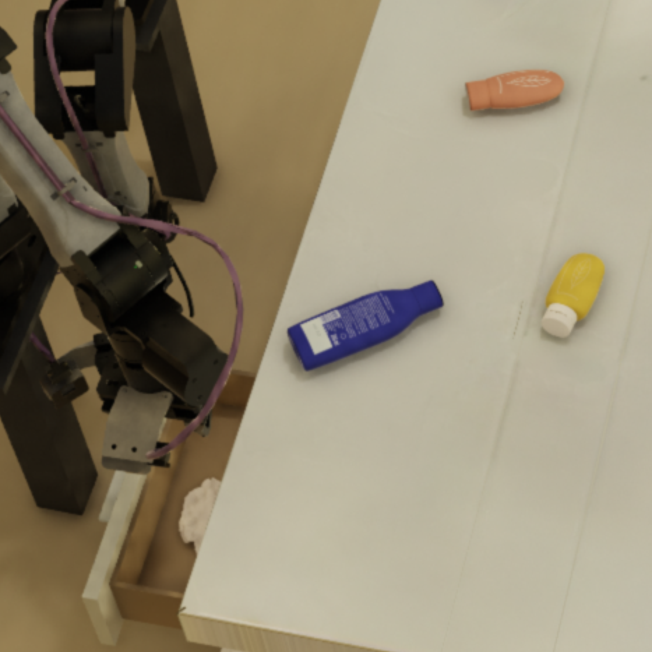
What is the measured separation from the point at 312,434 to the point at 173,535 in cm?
21.3

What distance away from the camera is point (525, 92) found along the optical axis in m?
2.623

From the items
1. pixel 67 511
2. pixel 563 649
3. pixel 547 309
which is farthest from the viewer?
pixel 67 511

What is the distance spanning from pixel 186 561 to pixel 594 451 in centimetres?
44.1

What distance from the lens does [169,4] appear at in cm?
279.5

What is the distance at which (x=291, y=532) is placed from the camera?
7.811ft

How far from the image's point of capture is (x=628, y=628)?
2281 millimetres

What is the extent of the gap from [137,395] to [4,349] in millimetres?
257

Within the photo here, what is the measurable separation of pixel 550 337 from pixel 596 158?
229mm

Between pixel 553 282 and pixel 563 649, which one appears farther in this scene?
pixel 553 282

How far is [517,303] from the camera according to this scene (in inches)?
98.45

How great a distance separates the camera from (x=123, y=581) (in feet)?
8.160

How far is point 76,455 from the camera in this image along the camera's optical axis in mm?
2820

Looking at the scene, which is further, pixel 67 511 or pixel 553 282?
pixel 67 511

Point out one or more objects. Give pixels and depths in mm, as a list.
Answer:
- yellow bottle (567, 296): 2461 mm
- orange-brown bottle (547, 88): 2627 mm
- blue bottle (339, 337): 2465 mm

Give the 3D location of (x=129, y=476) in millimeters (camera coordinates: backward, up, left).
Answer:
(-2509, -151, 197)

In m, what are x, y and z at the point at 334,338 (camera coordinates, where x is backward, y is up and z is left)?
(-2.465, -0.012, -0.008)

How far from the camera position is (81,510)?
2.868 m
